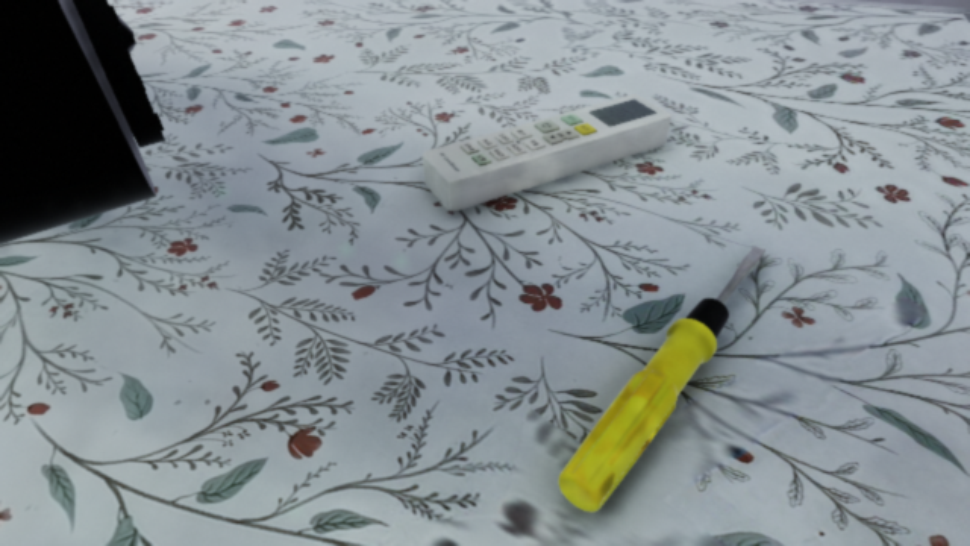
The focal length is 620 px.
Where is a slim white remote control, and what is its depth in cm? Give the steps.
Location: (605, 141)
Endpoints: (426, 184), (671, 117)
Size in pixels = √((671 − 426)² + (184 − 117)²) = 254 px
Real size ≈ 14.9 cm
Depth = focal length × real size ÷ size in pixels = 620 × 14.9 ÷ 254 = 36.4 cm
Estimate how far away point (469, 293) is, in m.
0.28
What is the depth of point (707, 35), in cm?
51.0
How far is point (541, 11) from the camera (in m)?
0.56
